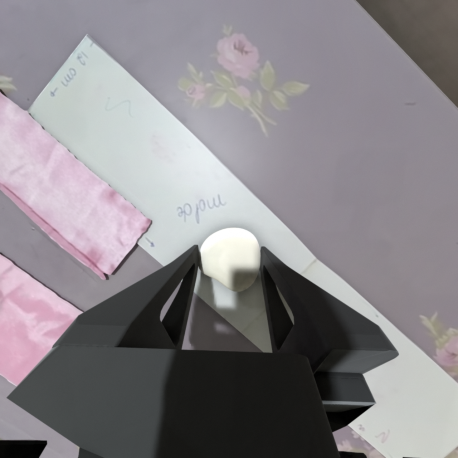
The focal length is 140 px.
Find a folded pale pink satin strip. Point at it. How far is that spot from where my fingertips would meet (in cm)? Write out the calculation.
Where the fingertips would meet: at (229, 252), depth: about 11.8 cm
Folded pale pink satin strip: at (66, 185), depth: about 12.9 cm
Forward = object depth - fingertip depth = 12.9 - 11.8 = 1.1 cm
Right of the fingertips: about -14.7 cm
Down from the fingertips: about -5.8 cm
Straight-line distance = sqrt(forward^2 + right^2 + down^2) = sqrt(1.1^2 + (-14.7)^2 + (-5.8)^2) = 15.8 cm
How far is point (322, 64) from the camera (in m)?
0.122
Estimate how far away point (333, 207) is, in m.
0.132
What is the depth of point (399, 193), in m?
0.130
